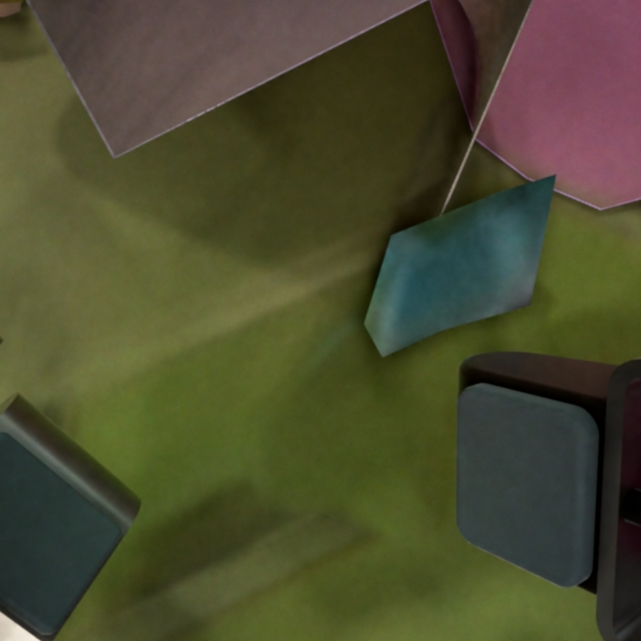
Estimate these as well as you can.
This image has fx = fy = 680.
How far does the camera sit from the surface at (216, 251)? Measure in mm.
Its depth is about 177 millimetres.

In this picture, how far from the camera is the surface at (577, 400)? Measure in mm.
I'd say 77 millimetres.

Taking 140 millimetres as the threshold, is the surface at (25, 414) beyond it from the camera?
No

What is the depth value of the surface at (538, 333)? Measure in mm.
Estimated at 173 millimetres.

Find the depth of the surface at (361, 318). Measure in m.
About 0.174 metres from the camera.

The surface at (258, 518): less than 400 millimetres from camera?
Yes

